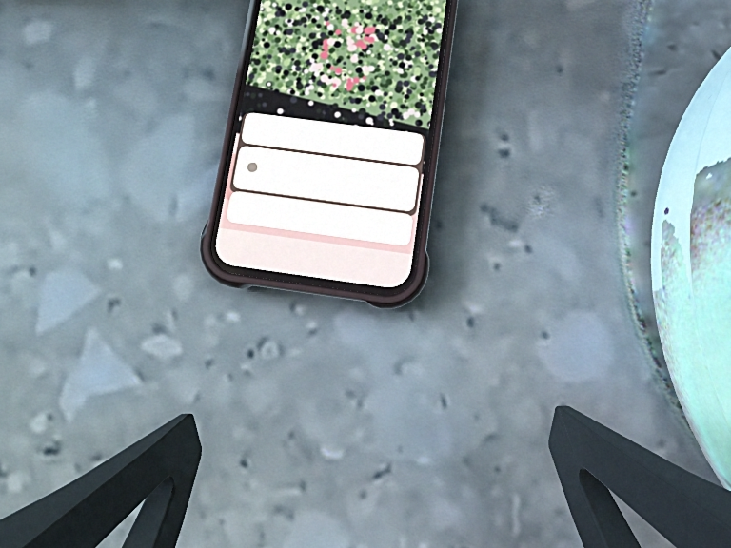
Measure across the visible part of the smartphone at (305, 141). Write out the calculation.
Physical size ≈ 8.0 cm
Opposite edges: (224, 133), (437, 156)
Apparent size = √((437 - 224)² + (156 - 133)²) = 214 px
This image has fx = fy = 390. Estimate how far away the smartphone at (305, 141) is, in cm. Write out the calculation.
Distance from the camera = focal length · physical size / apparent size = 390 · 8.0 / 214 = 14.6 cm
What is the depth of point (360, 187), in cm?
14.5
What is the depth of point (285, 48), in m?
0.152
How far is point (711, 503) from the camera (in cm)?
6.0
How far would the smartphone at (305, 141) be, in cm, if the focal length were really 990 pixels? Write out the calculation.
Distance from the camera = focal length · physical size / apparent size = 990 · 8.0 / 214 = 37.0 cm
